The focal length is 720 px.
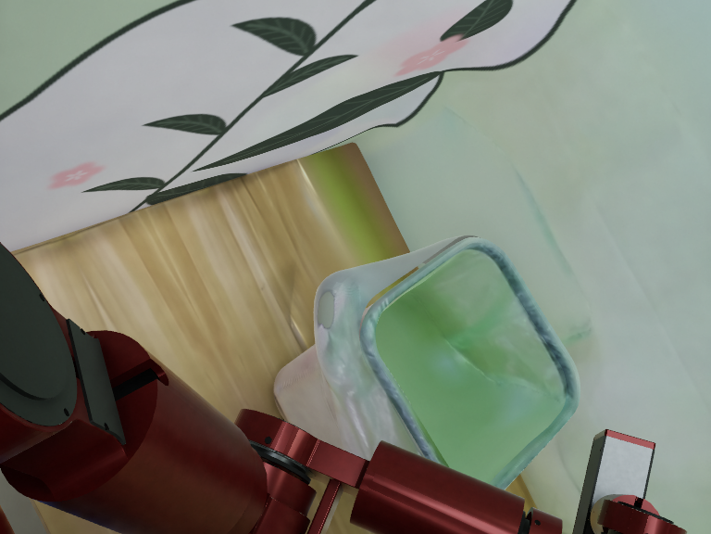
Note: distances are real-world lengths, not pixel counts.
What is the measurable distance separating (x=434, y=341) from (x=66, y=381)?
0.63m

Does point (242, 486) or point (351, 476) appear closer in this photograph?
point (242, 486)

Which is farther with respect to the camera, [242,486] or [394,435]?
[394,435]

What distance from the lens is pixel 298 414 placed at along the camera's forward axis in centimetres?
85.3

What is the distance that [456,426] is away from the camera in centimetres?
88.8

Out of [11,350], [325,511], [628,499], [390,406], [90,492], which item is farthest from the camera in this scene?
[390,406]

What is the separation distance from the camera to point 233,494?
414mm

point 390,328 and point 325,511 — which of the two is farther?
point 390,328

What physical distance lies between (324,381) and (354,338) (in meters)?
0.10

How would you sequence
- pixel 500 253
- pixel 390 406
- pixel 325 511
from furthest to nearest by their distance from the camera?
pixel 500 253
pixel 390 406
pixel 325 511

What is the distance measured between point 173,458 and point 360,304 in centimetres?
35.6

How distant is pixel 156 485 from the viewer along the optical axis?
34.8 centimetres

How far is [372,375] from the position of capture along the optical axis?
0.67 meters

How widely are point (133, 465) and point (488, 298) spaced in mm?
549

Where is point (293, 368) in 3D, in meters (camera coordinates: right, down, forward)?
(-0.073, 0.119, 0.840)

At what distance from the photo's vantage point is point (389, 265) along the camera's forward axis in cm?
73.3

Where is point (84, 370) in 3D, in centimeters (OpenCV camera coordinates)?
(-12.2, 4.7, 32.4)

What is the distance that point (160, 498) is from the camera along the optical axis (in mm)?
357

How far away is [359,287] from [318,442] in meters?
0.21

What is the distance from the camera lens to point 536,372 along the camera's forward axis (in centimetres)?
80.9

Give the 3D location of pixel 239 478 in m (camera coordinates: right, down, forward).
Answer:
(-0.068, 0.123, 0.417)

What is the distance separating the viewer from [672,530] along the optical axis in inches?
18.77

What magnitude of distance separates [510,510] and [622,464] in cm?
19.3
